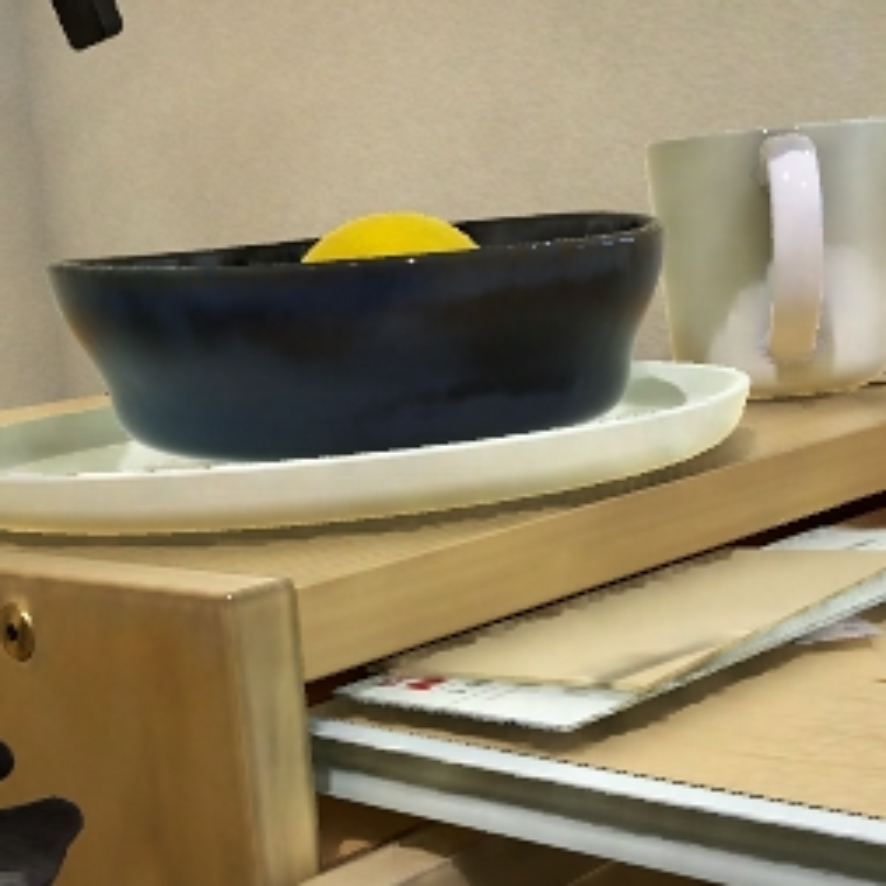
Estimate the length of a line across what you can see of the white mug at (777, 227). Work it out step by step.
Physical span ≈ 9.8 cm
Endpoints: (768, 126), (793, 402)
Span in pixels = √((793 - 768)² + (402 - 126)²) = 277 px
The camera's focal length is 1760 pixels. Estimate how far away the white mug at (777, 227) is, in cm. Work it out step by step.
Depth = focal length × physical span / span in pixels = 1760 × 9.8 / 277 = 62.3 cm
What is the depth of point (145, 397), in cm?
48.6
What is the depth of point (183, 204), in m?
1.112
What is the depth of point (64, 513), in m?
0.455
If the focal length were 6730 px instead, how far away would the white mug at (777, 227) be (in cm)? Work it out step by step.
Depth = focal length × physical span / span in pixels = 6730 × 9.8 / 277 = 238.1 cm
